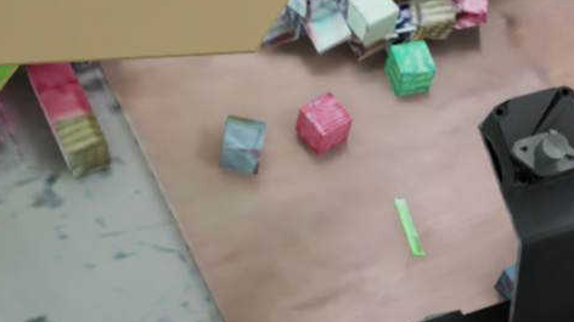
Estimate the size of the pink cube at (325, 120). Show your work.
Real span ≈ 2.7 cm
Endpoints: (304, 139), (342, 107)
Span in pixels = √((342 − 304)² + (139 − 107)²) = 50 px
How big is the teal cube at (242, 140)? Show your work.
Real span ≈ 2.8 cm
Endpoints: (237, 171), (247, 118)
Span in pixels = √((247 − 237)² + (171 − 118)²) = 54 px
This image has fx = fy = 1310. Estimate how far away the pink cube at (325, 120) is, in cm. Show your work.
Distance from the camera = focal length × real span ÷ span in pixels = 1310 × 2.7 ÷ 50 = 70.7 cm
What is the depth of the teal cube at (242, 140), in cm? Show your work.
Distance from the camera = focal length × real span ÷ span in pixels = 1310 × 2.8 ÷ 54 = 67.9 cm
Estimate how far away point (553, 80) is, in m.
0.737
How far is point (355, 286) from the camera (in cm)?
64.5
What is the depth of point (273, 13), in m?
0.415
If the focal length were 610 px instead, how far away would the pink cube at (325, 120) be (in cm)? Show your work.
Distance from the camera = focal length × real span ÷ span in pixels = 610 × 2.7 ÷ 50 = 32.9 cm
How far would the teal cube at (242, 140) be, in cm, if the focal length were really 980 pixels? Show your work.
Distance from the camera = focal length × real span ÷ span in pixels = 980 × 2.8 ÷ 54 = 50.8 cm
